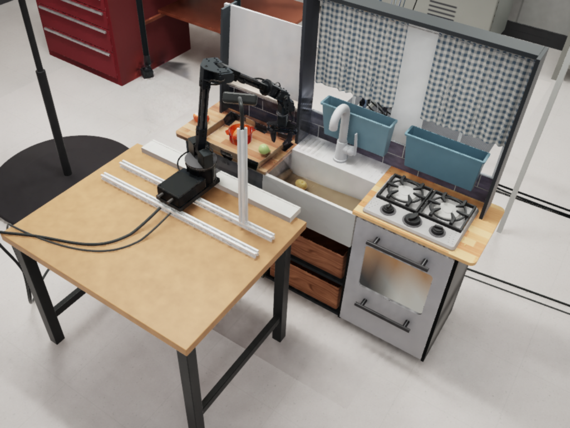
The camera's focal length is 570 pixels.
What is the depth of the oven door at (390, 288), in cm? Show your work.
Actual span ≈ 31.3 cm
Edges: (347, 269), (437, 309)
Span in pixels = sqrt((437 - 347)^2 + (309 - 269)^2) = 98 px
Depth = focal length * actual span / span in pixels = 570 * 31.3 / 98 = 182.1 cm
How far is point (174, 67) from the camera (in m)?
3.443
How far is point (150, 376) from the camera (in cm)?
189.0
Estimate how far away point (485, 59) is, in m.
1.525
